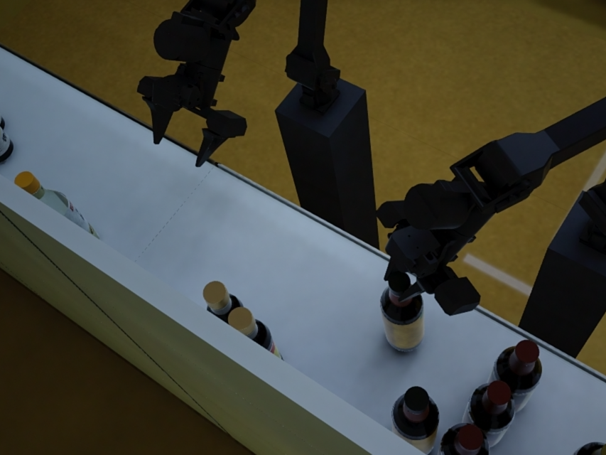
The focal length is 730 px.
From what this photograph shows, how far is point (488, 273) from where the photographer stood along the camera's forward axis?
2534 millimetres

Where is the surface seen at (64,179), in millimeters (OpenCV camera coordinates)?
(-503, -101, 1525)

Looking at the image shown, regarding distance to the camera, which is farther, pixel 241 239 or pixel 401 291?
pixel 241 239

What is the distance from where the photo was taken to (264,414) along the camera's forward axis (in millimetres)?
1079

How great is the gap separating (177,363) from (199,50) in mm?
567

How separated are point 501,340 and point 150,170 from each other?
77.3 centimetres

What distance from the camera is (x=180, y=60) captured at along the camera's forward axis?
3.436ft

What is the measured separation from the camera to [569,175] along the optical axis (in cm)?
266.9

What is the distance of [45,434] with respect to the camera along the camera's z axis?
2474 millimetres

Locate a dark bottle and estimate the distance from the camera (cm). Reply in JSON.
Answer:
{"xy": [490, 406], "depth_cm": 98.7}

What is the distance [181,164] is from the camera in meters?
1.503

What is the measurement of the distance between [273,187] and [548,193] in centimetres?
102.5

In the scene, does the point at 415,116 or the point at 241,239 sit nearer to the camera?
the point at 241,239

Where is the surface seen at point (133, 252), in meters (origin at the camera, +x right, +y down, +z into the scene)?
(-0.333, 0.049, 1.420)

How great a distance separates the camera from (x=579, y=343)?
61.21 inches

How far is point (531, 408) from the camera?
1186 mm

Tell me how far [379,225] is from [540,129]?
2.410 feet

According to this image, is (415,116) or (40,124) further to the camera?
(415,116)
